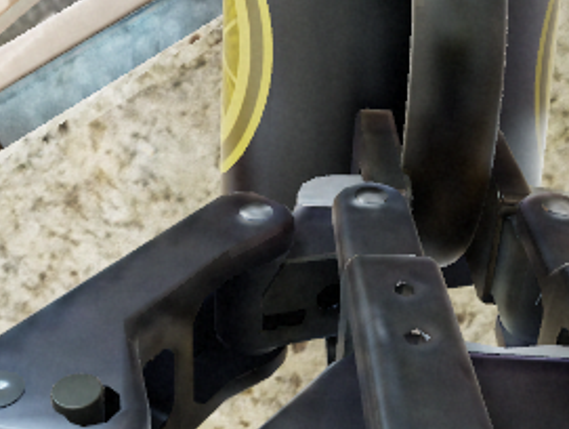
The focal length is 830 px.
1. I'd like the distance from the camera to point (x=536, y=261). Measure in mm.
120 millimetres.
2. I'd like the distance from the camera to point (x=349, y=251). Measure in mm.
116 millimetres.
3. I'd like the distance from the camera to point (x=416, y=144). Measure in mm.
140 millimetres.
4. I'd like the distance from the camera to point (x=523, y=270). Measure in mm.
132 millimetres.
5. I'd like the distance from the camera to point (x=385, y=87). Measure in mm.
173 millimetres.
6. I'd like the distance from the camera to point (x=106, y=97). Measure in mm.
430 millimetres.
